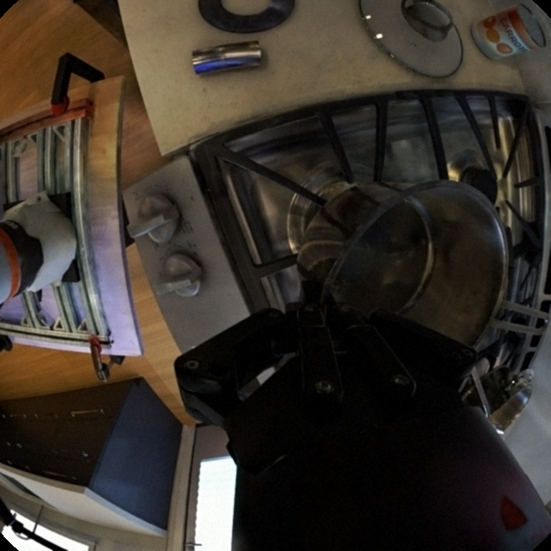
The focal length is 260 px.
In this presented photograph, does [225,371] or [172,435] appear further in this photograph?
[172,435]

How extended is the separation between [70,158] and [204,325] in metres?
0.39

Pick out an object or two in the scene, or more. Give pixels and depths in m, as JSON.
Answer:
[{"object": "range knob", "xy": [186, 283], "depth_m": 0.254}, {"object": "glass lid", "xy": [398, 34], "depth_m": 0.194}]

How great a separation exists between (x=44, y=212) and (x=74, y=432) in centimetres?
140.9

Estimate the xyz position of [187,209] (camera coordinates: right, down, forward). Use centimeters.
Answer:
(-9.0, -6.7, 25.0)

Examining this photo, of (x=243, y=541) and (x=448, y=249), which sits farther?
(x=448, y=249)

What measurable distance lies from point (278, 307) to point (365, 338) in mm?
272

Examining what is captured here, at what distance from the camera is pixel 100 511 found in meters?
0.68

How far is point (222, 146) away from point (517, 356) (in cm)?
71.9

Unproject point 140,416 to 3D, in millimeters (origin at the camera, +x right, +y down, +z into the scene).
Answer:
(-809, 844, 1249)

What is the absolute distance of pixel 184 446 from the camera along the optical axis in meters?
1.51

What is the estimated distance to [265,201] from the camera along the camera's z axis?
310mm

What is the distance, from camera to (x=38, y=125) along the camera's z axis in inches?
11.27

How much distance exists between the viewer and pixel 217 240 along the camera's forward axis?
25.9 cm

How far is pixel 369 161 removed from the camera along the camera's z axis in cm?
30.1

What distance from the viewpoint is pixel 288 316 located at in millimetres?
128

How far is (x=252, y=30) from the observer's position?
200 mm

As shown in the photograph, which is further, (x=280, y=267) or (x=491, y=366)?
(x=491, y=366)
